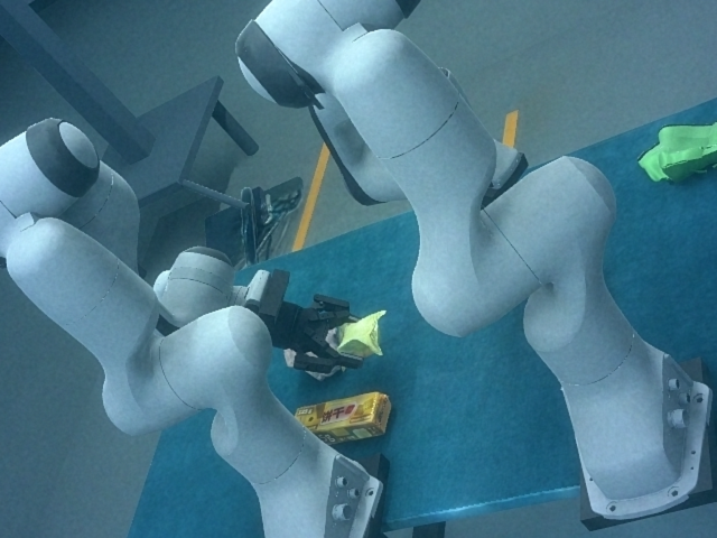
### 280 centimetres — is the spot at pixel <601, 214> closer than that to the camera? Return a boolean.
True

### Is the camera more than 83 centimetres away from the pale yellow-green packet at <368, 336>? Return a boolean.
True

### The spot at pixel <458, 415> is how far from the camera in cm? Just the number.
173

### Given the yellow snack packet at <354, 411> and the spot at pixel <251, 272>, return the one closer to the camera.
yellow snack packet at <354, 411>

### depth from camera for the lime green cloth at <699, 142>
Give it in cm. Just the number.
179

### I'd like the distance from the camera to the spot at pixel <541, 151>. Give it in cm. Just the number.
335

